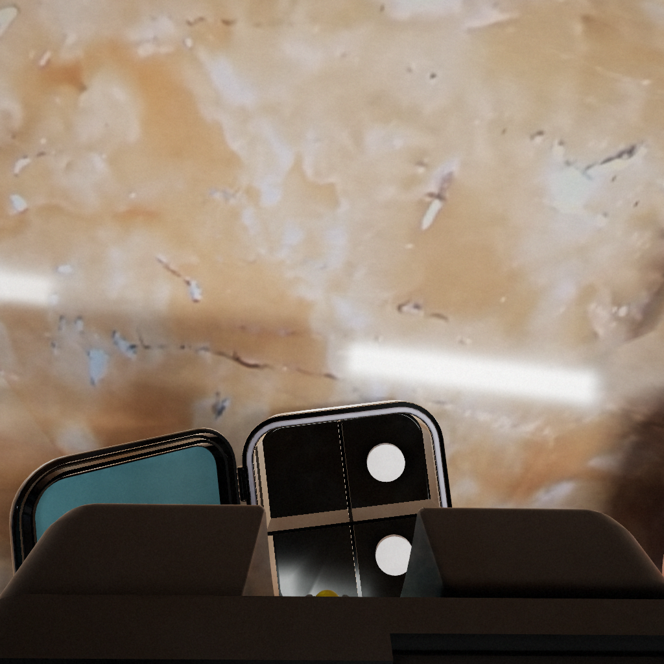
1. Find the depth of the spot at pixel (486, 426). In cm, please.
Around 18.4cm
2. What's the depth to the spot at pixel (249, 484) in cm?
Around 16.5cm
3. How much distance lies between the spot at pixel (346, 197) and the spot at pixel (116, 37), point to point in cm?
Around 10.4cm
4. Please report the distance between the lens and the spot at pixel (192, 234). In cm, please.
Around 18.6cm
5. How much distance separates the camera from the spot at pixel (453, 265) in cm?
Around 18.7cm
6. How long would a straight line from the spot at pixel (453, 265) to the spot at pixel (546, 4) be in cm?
Around 10.5cm
